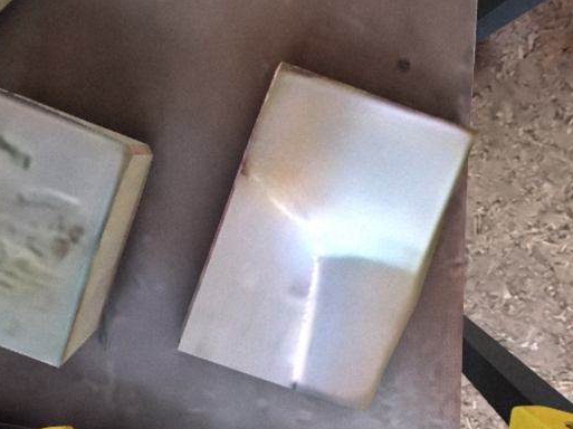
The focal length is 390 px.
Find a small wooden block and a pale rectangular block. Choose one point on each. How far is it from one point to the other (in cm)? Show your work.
Small wooden block: at (6, 246), depth ≈ 13.8 cm
Pale rectangular block: at (372, 209), depth ≈ 15.7 cm
Gap across the image ≈ 13.3 cm
Depth gap = 15.7 − 13.8 = 1.9 cm
Total distance = √(gap across the image² + depth gap²) = √(13.3² + 1.9²) = 13.4 cm
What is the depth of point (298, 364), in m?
0.162
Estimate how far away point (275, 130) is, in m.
0.153
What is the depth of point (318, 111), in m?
0.153
